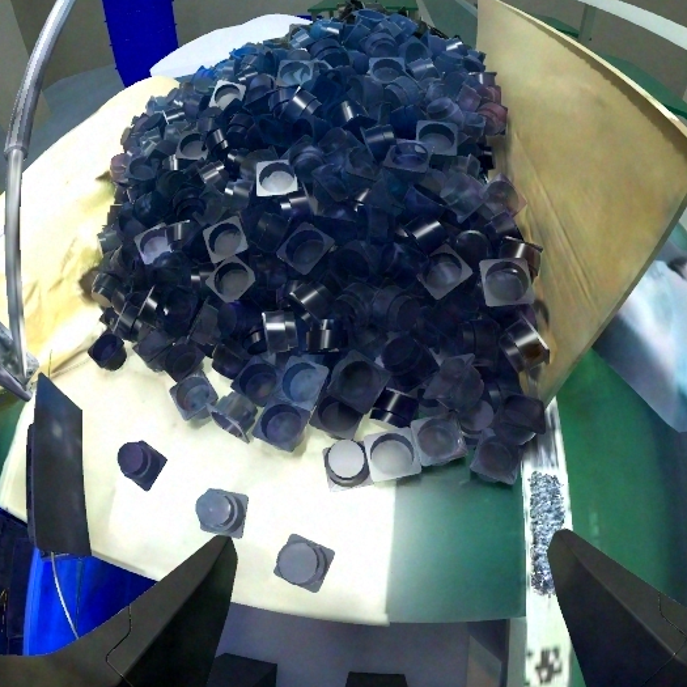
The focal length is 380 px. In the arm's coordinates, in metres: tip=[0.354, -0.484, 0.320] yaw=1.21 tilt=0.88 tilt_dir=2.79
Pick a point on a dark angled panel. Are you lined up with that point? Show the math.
Dark angled panel: at (64, 439)
Spot straight below the gripper: (382, 559)
Error right in the image ≈ -0.337 m
Error up in the image ≈ 0.076 m
Image right, in the arm's axes = (cos(yaw), sin(yaw)) = (cos(1.21), sin(1.21)) = (0.353, 0.936)
Image up, in the arm's axes = (-sin(yaw), cos(yaw)) = (-0.936, 0.353)
Move = error right · image right + error up · image up = -0.337 · (0.353, 0.936) + 0.076 · (-0.936, 0.353) = (-0.190, -0.289) m
Goal = tip + move = (0.354, -0.484) + (-0.190, -0.289) = (0.164, -0.773) m
Distance to move = √((-0.190)² + (-0.289)²) = 0.346 m
Lined up (within 0.02 m)? 0.346 ≥ 0.02, so no
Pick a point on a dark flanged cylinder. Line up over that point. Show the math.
Dark flanged cylinder: at (144, 463)
Spot straight below the gripper: (382, 559)
Error right in the image ≈ -0.226 m
Error up in the image ≈ 0.067 m
Image right, in the arm's axes = (cos(yaw), sin(yaw)) = (cos(1.21), sin(1.21)) = (0.353, 0.936)
Image up, in the arm's axes = (-sin(yaw), cos(yaw)) = (-0.936, 0.353)
Move = error right · image right + error up · image up = -0.226 · (0.353, 0.936) + 0.067 · (-0.936, 0.353) = (-0.142, -0.188) m
Goal = tip + move = (0.354, -0.484) + (-0.142, -0.188) = (0.212, -0.672) m
Distance to move = √((-0.142)² + (-0.188)²) = 0.236 m
Lined up before the move (within 0.02 m)? 0.236 ≥ 0.02, so no
